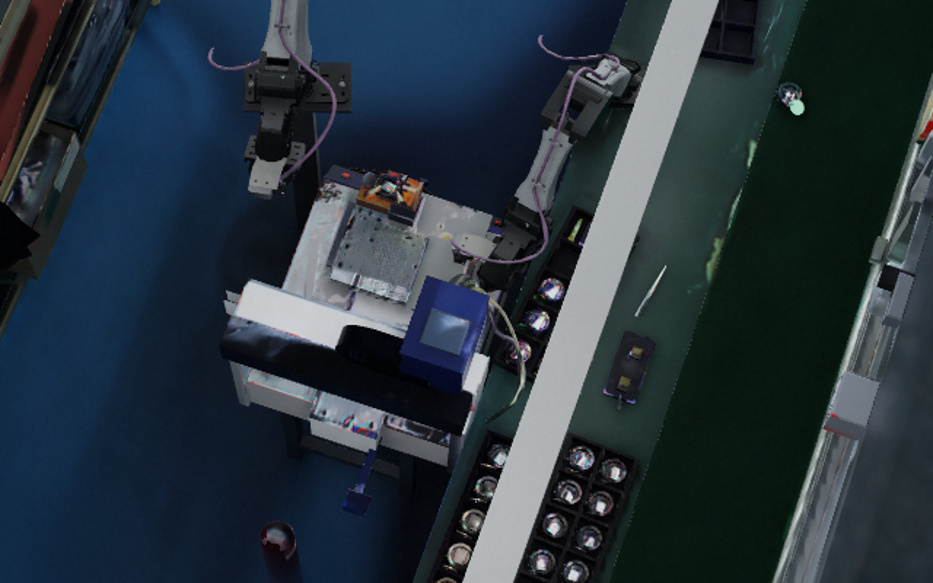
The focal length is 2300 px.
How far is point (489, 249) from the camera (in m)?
4.345
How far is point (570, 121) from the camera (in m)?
4.068
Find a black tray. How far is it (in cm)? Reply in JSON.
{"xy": [591, 480], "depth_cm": 424.0}
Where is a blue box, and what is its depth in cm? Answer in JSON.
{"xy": [429, 343], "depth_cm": 394.8}
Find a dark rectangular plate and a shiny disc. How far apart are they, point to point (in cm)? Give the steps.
Dark rectangular plate: pixel (629, 365), depth ~ 433.4 cm
Shiny disc: pixel (531, 324), depth ~ 435.1 cm
Offset across the image ~ 19.9 cm
Depth offset = 435.1 - 433.4 = 1.7 cm
Straight-line distance = sqrt(offset across the image**2 + depth offset**2) = sqrt(19.9**2 + 1.7**2) = 20.0 cm
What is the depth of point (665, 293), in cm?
439.2
